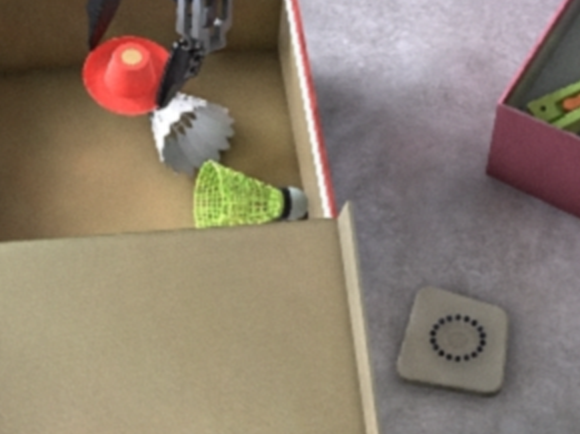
Prompt: If you measured straight from the red toy hat at [137, 85] to the lime green toy at [577, 117] with a ruler, what would you get?
Response: That's roughly 1.1 feet.

Prompt: If you measured straight from the point at [549, 155] to the yellow-green shuttlecock at [283, 199] with a ruler, what would you get?
Response: That's roughly 0.6 feet.

Prompt: If you measured straight from the point at [147, 359] to the point at [93, 87] with a ruler, what would you get?
Response: That's roughly 0.7 feet.

Prompt: If you measured straight from the point at [295, 391] to the point at [107, 11] with a ruler, what would you get?
Response: That's roughly 1.0 feet.

Prompt: If you measured straight from the point at [273, 219] to the point at [331, 429] with a ruler, what would you get?
Response: That's roughly 0.8 feet.

Prompt: From the camera, how far is the point at [107, 11]?
Response: Roughly 9.4 feet from the viewpoint.

Prompt: Depth estimate for the yellow-green shuttlecock at [283, 199], please.
Response: Maybe 9.7 feet.

